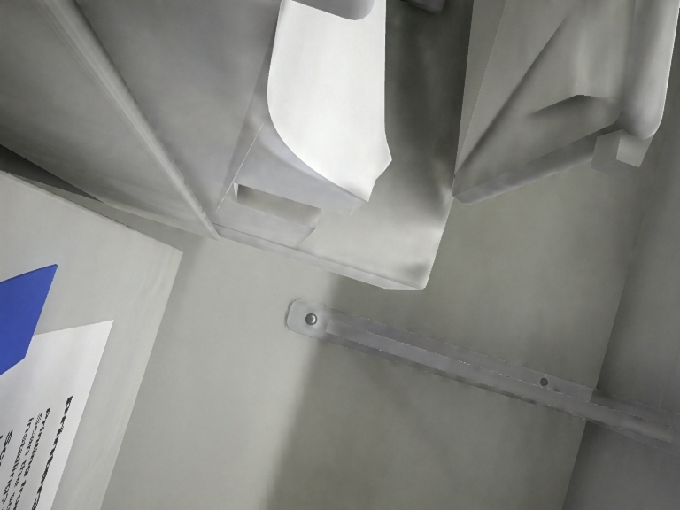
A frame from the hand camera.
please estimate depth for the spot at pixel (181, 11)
around 8.7 centimetres
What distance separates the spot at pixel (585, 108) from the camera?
around 22.3 centimetres
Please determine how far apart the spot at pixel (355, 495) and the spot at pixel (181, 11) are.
around 63.2 centimetres
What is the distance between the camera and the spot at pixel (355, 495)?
around 67.0 centimetres
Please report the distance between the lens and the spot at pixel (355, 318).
around 67.3 centimetres
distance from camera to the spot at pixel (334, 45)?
around 15.7 centimetres
